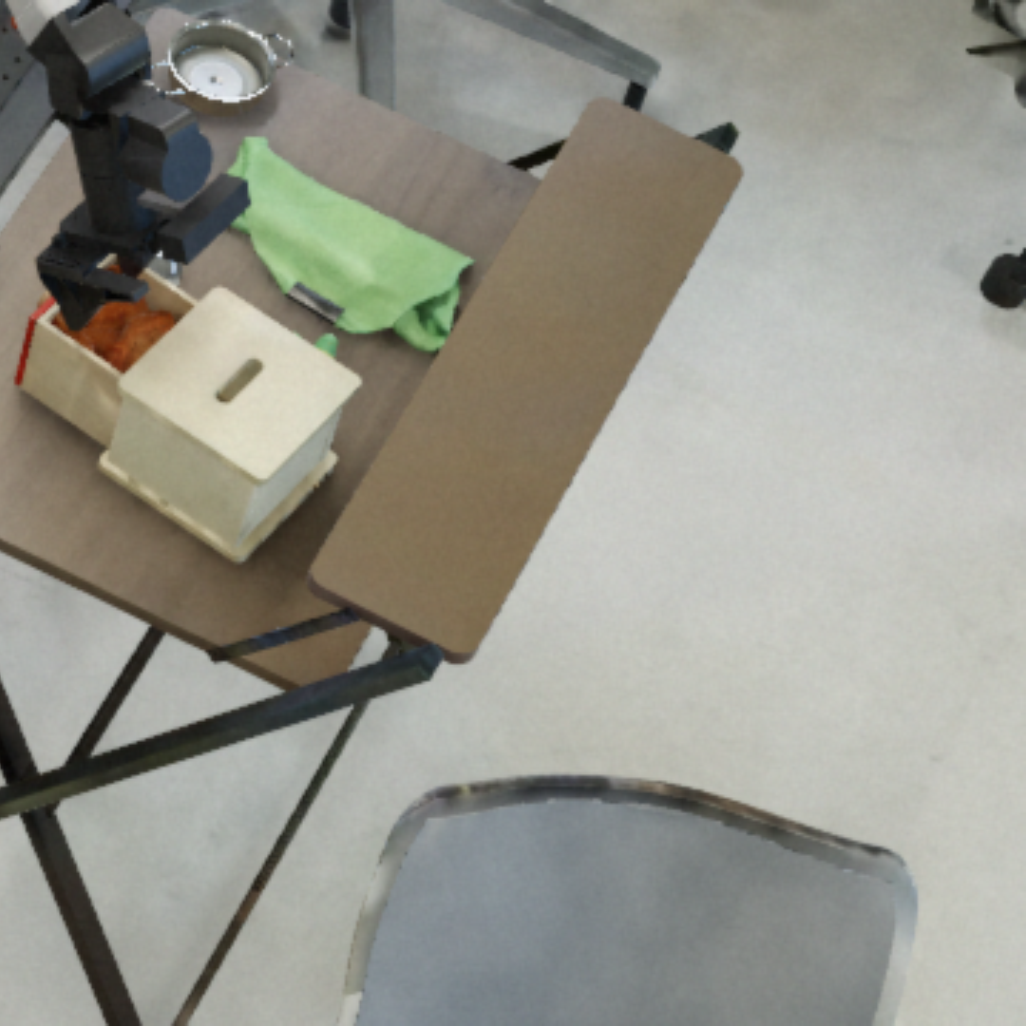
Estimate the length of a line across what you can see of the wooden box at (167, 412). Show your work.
True size ≈ 18.4 cm
Edge pixels: (119, 484), (243, 299)
Size in the image = √((243 − 119)² + (484 − 299)²) = 223 px
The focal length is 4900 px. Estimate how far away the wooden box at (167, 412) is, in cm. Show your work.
Distance from the camera = focal length × true size ÷ size in the image = 4900 × 18.4 ÷ 223 = 404.3 cm
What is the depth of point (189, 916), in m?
4.669
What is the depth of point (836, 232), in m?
5.350
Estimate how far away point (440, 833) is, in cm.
368.5
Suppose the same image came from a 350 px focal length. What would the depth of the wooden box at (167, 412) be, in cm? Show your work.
Distance from the camera = focal length × true size ÷ size in the image = 350 × 18.4 ÷ 223 = 28.9 cm
